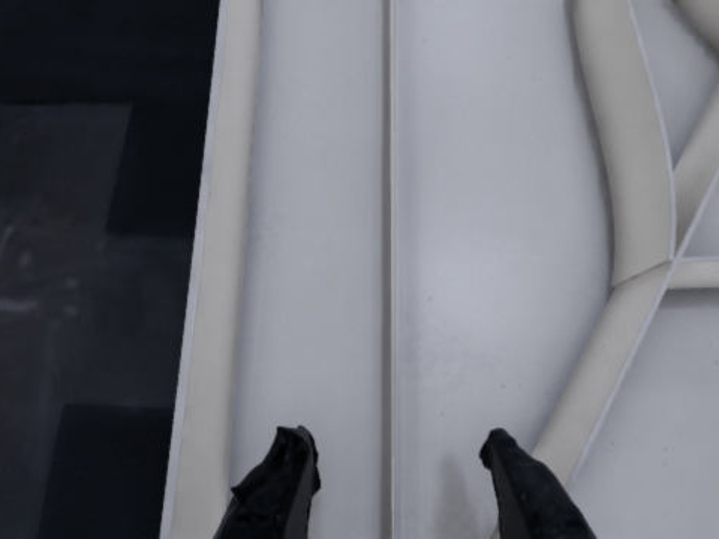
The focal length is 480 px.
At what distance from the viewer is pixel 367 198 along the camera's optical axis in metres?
0.174

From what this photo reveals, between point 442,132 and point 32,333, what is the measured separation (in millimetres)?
163

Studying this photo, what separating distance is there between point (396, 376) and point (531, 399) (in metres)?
0.057

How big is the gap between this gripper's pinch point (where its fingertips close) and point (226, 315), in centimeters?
7.6

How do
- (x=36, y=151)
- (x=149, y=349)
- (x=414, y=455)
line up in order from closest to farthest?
(x=414, y=455), (x=149, y=349), (x=36, y=151)

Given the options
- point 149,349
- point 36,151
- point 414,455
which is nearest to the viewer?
point 414,455

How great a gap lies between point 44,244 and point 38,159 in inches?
1.39

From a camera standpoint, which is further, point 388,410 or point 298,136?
point 298,136

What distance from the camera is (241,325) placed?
16.6 centimetres

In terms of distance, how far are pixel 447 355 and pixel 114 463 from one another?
114 mm

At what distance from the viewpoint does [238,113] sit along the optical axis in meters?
0.167

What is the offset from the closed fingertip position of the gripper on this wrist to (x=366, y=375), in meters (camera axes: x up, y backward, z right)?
(0.002, -0.054, -0.008)

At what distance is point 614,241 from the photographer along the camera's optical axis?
0.162 metres

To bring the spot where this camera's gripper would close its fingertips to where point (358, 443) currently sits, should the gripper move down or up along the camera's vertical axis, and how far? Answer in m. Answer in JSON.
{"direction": "down", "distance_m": 0.019}

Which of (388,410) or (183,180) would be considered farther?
(183,180)

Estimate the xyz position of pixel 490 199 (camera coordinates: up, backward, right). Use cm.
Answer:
(2.5, -17.0, 4.8)

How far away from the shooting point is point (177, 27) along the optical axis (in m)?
0.204

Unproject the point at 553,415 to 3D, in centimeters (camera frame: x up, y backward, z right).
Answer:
(-4.7, -14.8, 6.2)

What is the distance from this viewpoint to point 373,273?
0.547ft

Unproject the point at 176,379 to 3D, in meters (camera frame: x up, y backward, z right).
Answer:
(-0.037, -0.167, -0.062)

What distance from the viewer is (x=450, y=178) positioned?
0.173 meters

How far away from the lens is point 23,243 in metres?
0.185

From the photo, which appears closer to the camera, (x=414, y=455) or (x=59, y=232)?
(x=414, y=455)

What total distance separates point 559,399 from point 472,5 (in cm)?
15.7

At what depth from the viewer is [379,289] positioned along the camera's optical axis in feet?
0.542

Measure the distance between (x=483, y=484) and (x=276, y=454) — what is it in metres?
0.084

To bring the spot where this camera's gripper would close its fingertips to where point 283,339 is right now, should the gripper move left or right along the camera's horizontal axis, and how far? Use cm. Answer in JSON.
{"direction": "left", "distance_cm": 3.5}
